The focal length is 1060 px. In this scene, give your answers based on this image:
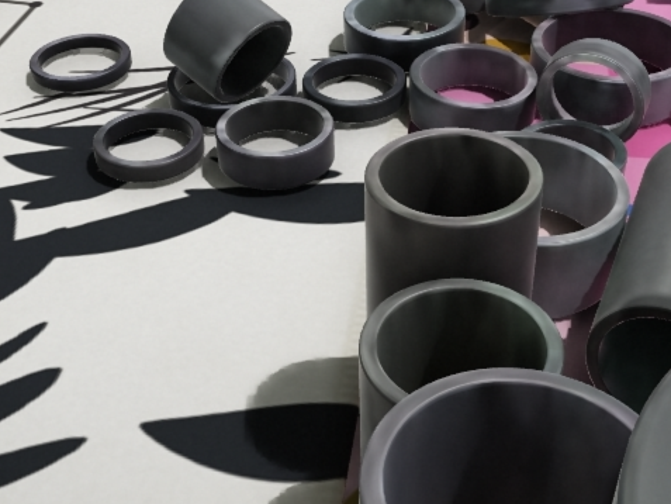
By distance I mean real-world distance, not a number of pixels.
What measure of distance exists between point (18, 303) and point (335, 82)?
3.39 inches

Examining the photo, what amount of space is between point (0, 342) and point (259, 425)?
45 mm

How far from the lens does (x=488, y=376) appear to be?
3.92 inches

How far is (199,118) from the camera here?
210mm

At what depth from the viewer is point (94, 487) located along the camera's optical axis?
144 mm

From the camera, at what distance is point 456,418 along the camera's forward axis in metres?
0.101

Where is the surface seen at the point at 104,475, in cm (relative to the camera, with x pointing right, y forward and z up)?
(-3.1, 14.5, -3.0)

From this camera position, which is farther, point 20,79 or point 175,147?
point 20,79

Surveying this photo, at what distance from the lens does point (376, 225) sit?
0.417 ft

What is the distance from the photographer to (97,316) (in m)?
0.170

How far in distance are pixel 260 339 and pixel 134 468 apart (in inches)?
1.14

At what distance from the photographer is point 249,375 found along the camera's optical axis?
15.9cm

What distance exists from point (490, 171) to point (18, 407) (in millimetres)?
76

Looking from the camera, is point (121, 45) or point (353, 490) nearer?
point (353, 490)

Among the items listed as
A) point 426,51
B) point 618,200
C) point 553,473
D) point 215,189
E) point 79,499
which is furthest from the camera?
point 426,51

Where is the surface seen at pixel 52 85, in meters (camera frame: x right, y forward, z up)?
(-0.059, 0.223, 0.035)

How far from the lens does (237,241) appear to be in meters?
0.184

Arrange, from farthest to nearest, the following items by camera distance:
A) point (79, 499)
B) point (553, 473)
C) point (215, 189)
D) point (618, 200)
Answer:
point (215, 189) → point (618, 200) → point (79, 499) → point (553, 473)

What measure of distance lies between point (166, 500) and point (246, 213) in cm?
6.3

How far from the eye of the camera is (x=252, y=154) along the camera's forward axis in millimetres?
190

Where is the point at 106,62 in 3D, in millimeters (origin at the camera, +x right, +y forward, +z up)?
(-51, 236, 42)

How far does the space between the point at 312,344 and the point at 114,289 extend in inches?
1.40

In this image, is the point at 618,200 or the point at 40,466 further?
the point at 618,200
